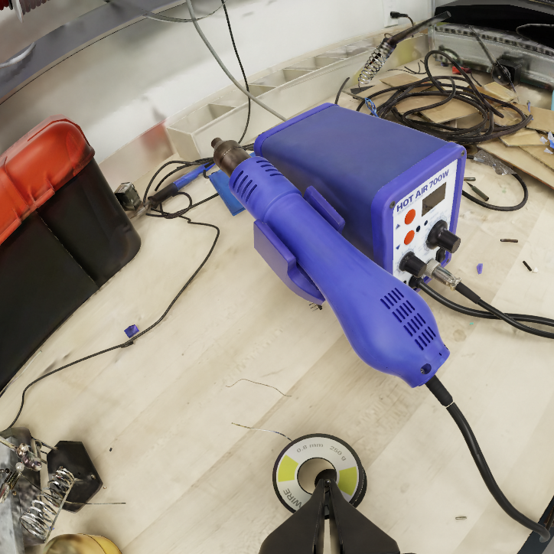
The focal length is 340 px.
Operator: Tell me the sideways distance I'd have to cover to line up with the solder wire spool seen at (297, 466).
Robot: Left: 1.8 centimetres
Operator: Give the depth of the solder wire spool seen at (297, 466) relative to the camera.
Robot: 18.6 centimetres
